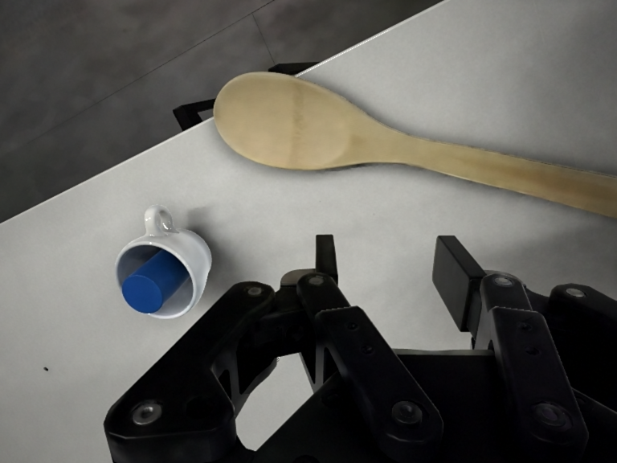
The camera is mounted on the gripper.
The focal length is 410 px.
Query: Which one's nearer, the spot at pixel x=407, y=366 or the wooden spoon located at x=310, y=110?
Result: spot at pixel x=407, y=366
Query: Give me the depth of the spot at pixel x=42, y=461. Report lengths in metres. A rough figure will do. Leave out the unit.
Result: 0.48
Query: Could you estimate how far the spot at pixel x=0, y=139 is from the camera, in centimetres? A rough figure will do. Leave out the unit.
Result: 133
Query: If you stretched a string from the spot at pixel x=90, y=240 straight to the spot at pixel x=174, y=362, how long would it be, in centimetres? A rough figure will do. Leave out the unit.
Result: 29
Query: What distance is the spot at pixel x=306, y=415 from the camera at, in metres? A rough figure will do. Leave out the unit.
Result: 0.08
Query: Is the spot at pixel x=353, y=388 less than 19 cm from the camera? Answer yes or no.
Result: Yes
